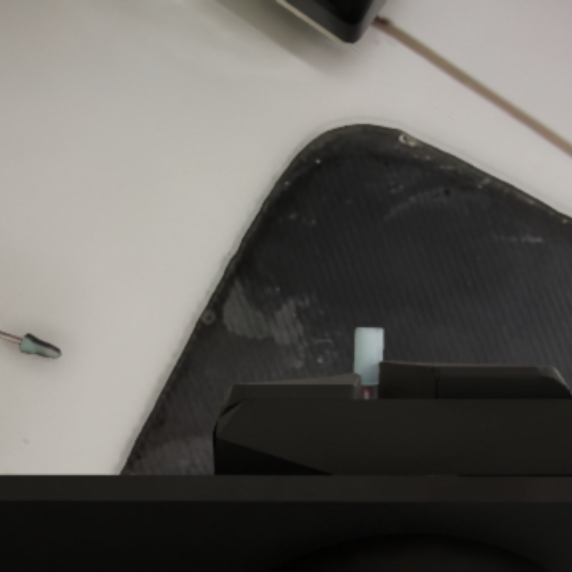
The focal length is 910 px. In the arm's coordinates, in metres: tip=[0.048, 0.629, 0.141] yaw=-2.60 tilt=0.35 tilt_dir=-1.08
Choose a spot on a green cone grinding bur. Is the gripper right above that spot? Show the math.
Green cone grinding bur: at (46, 351)
Where the gripper would land: (348, 376)
Error right in the image ~ -0.099 m
Error up in the image ~ 0.007 m
Image right, in the arm's axes = (cos(yaw), sin(yaw)) = (cos(-2.60), sin(-2.60)) = (-0.857, -0.516)
Image up, in the arm's axes = (-sin(yaw), cos(yaw)) = (0.516, -0.857)
Move = error right * image right + error up * image up = -0.099 * (-0.857, -0.516) + 0.007 * (0.516, -0.857) = (0.088, 0.045) m
Goal = tip + move = (0.048, 0.629) + (0.088, 0.045) = (0.136, 0.674) m
Length of the move = sqrt(0.088**2 + 0.045**2) = 0.099 m
Lined up (within 0.02 m)? 0.099 >= 0.02, so no
